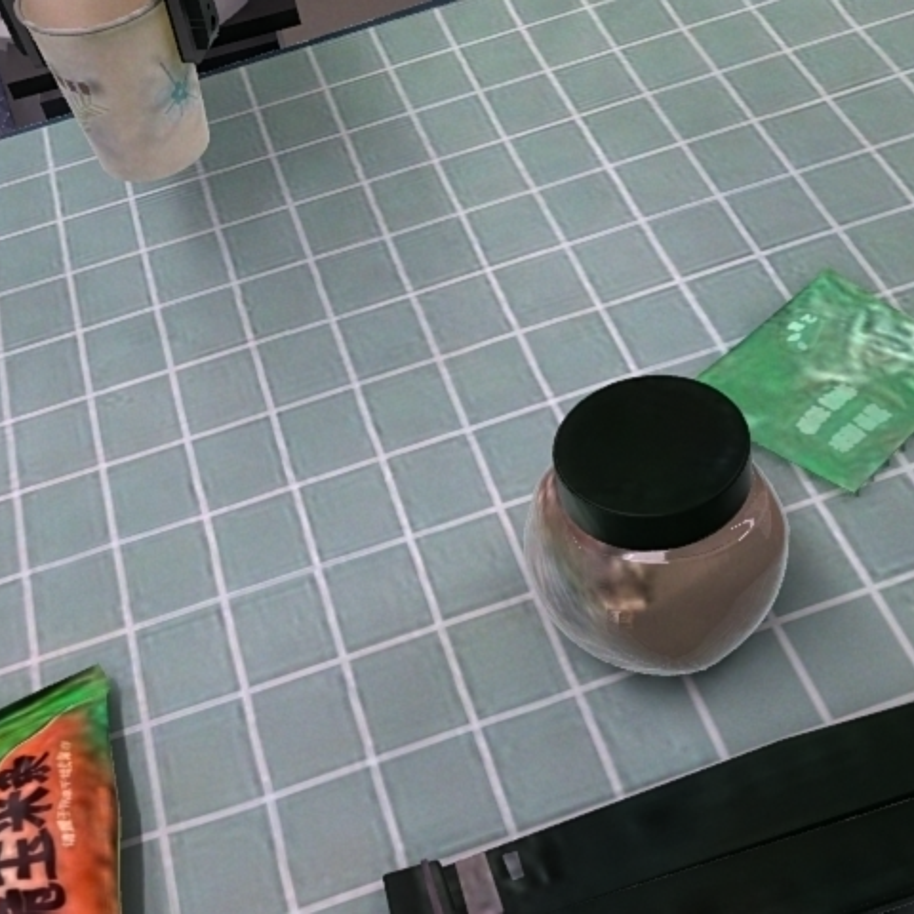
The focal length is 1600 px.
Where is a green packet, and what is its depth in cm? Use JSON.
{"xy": [802, 391], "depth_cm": 64.0}
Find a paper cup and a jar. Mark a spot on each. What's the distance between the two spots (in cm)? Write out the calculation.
Paper cup: at (113, 56), depth ≈ 65.8 cm
Jar: at (619, 615), depth ≈ 52.1 cm
Offset across the image ≈ 29.1 cm
Depth offset = 65.8 − 52.1 = 13.7 cm
Straight-line distance = √(offset across the image² + depth offset²) = √(29.1² + 13.7²) = 32.2 cm
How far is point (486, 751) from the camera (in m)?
0.557
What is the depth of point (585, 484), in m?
0.517
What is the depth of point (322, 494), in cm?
65.6
